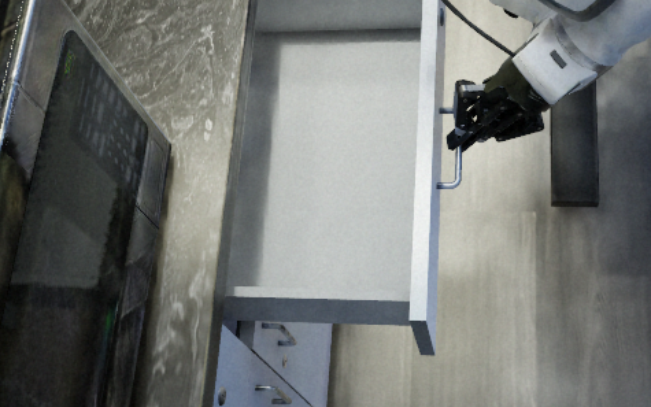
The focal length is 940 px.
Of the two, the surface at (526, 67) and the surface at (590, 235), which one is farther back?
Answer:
The surface at (590, 235).
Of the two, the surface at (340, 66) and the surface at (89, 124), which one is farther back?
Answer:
The surface at (340, 66).
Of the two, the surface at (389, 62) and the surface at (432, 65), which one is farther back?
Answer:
The surface at (389, 62).
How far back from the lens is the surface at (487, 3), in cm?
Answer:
~207 centimeters.
